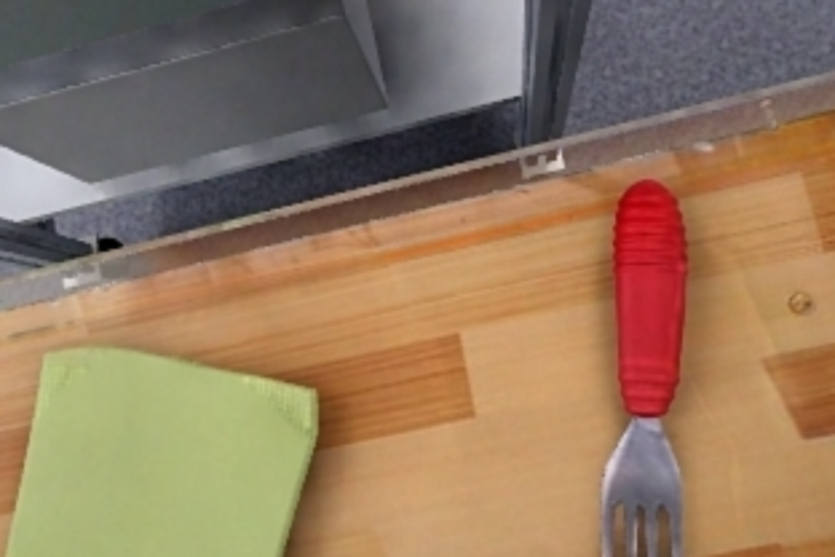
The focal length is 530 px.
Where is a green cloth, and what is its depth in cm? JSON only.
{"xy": [156, 480], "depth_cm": 18.0}
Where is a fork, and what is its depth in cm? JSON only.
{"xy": [651, 384], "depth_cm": 16.7}
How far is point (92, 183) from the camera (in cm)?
56.6
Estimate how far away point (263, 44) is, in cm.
41.4
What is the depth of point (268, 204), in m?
0.747
